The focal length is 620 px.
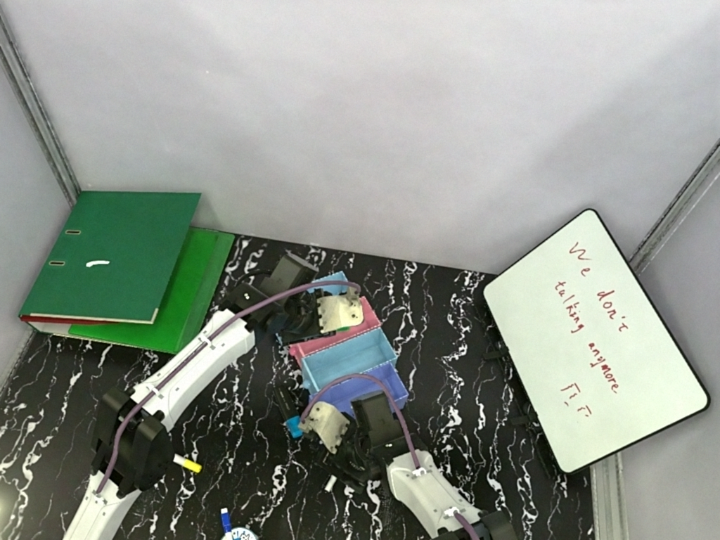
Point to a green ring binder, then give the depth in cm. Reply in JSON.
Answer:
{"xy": [90, 271], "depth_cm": 122.8}

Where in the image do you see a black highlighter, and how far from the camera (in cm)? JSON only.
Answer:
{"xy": [280, 390], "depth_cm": 119.9}

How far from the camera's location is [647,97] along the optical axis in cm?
98.6

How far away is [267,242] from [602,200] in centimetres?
71.3

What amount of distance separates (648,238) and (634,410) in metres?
0.358

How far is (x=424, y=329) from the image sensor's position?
1313 mm

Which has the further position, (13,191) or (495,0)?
(13,191)

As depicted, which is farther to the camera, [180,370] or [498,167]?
[498,167]

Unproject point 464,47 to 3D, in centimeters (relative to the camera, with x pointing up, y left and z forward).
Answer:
(34.2, -16.1, 95.7)

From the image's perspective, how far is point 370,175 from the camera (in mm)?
1218

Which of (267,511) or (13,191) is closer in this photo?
(267,511)

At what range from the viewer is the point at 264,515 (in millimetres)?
1082

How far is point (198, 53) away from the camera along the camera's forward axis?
1034 mm

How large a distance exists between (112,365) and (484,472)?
74.3 centimetres

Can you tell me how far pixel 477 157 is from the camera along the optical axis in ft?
3.740

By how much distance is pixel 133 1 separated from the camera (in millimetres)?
970

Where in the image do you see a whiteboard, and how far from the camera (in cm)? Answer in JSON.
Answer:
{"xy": [550, 332], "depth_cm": 120.7}

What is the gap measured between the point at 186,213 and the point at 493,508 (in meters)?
0.823

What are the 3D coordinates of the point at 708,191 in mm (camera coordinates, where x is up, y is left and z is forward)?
(135, -599, 1070)

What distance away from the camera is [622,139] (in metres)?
1.061
